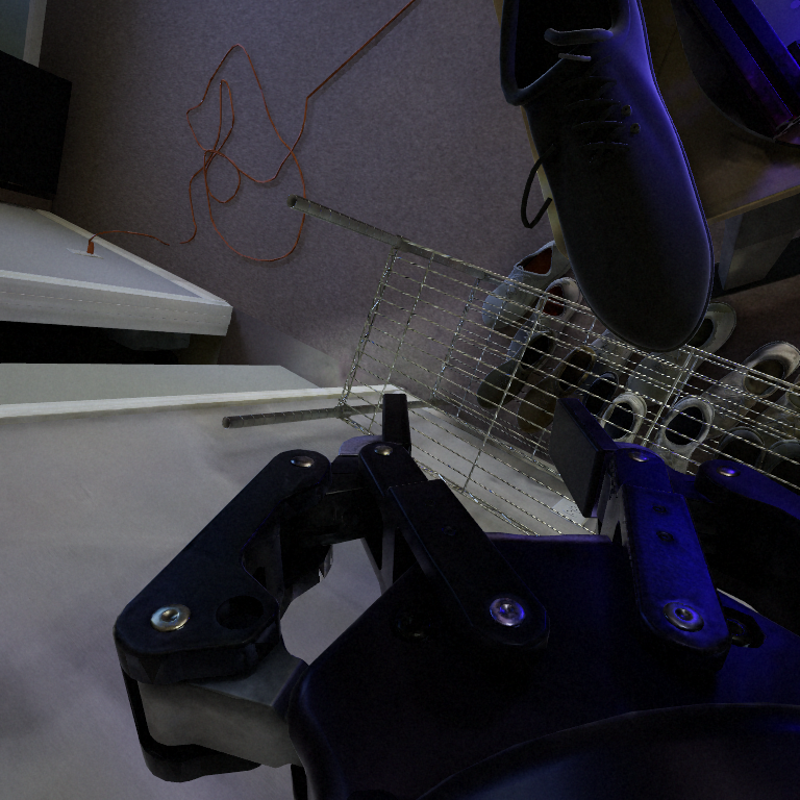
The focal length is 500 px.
[request] Which way and how far, on each of its three axes, should the hand travel to reach the black shoe at [603, 133]? Reply in plain English.
[reply] 10.8 cm right, 10.8 cm up and 20.3 cm forward in the gripper frame.
[request] Which way and how far, on each of its three axes, should the hand travel to reach the spot at [570, 16]? Reply in plain English.
[reply] 10.6 cm right, 19.5 cm up and 29.3 cm forward in the gripper frame.
[request] Which way and how far, on each of its three axes, should the hand travel to reach the spot at [564, 96]? Reply in plain English.
[reply] 8.6 cm right, 13.2 cm up and 22.0 cm forward in the gripper frame.
[request] Which way and how far, on each of its three axes, should the hand travel to reach the spot at [59, 796]? Reply in plain English.
[reply] 26.1 cm left, 31.5 cm down and 6.9 cm forward in the gripper frame.
